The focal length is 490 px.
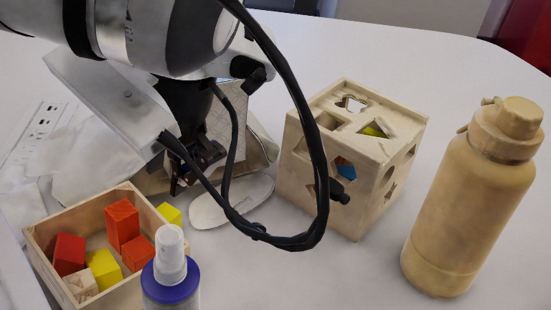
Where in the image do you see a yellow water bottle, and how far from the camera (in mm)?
[459, 212], 522 mm

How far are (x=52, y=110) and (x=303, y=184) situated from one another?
1.444 ft

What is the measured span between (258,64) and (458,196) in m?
0.252

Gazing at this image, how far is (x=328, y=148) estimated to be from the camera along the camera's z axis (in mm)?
610

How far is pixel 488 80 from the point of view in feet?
3.469

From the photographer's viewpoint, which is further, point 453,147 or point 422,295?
point 422,295

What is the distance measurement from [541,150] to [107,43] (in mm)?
816

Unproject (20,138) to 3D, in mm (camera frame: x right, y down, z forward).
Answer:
(-384, -24, 745)

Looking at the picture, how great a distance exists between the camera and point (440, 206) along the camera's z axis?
1.767ft

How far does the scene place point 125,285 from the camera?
1.653 ft

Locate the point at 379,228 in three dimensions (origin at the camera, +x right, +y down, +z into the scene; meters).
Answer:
(0.144, 0.102, 0.685)

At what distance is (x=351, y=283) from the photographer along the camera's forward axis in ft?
1.993

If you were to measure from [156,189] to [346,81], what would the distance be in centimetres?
30.4

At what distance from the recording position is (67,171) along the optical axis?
0.628 m

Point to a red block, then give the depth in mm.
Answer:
(125,213), 571 mm

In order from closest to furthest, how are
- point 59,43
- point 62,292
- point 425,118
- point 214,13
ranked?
point 214,13, point 59,43, point 62,292, point 425,118

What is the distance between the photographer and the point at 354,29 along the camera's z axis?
118.2 centimetres

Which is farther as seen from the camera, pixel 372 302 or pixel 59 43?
pixel 372 302

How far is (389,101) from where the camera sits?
0.679 m
